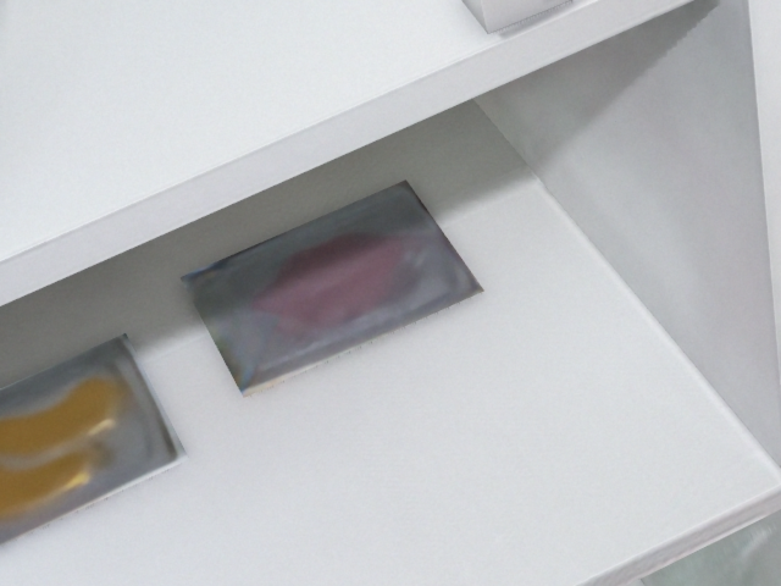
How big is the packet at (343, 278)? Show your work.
Actual size ≈ 11.1 cm
Edge pixels: (211, 338), (444, 234)
Apparent size = √((444 − 211)² + (338 − 234)²) = 255 px
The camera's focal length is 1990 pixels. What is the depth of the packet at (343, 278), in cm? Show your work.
Depth = focal length × actual size / apparent size = 1990 × 11.1 / 255 = 86.6 cm
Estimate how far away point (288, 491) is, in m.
0.783
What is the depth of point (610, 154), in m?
0.775
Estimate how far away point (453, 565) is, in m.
0.742
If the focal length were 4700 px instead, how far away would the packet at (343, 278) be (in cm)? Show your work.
Depth = focal length × actual size / apparent size = 4700 × 11.1 / 255 = 204.6 cm
